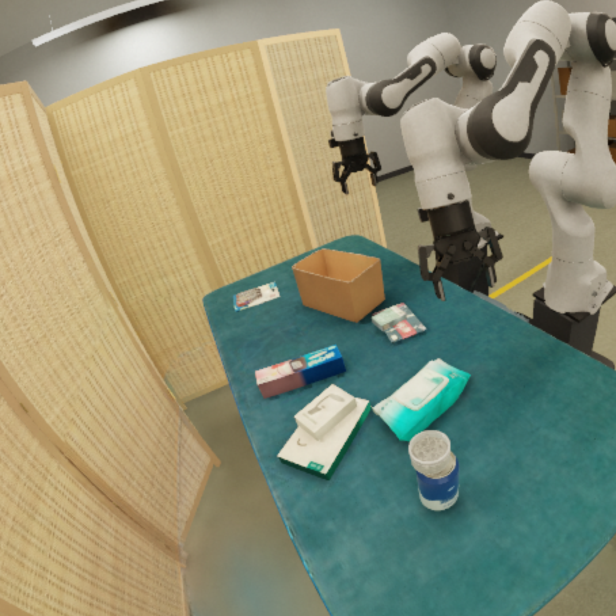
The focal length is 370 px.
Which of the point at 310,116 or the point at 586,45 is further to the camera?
the point at 310,116

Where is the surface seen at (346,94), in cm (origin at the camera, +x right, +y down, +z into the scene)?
(9.8, -56.7, 87.8)

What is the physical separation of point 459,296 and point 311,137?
47.95 inches

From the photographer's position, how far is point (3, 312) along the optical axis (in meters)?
0.737

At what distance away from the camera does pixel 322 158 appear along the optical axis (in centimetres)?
184.7

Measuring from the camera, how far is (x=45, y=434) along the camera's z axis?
31.95 inches

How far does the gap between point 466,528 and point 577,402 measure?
0.333 meters

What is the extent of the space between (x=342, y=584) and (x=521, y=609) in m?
0.265

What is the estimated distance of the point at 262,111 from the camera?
5.235 feet

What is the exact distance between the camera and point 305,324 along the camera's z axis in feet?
3.585

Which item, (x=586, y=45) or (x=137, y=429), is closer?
(x=586, y=45)

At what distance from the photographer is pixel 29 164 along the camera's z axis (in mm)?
806

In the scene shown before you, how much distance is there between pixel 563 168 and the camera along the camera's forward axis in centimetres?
63.2

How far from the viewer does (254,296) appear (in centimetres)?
128.8

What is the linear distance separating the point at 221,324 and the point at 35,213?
2.241 ft

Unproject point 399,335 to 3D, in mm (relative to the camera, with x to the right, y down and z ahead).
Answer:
(227, 72, 915)

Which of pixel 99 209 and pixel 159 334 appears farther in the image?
pixel 159 334
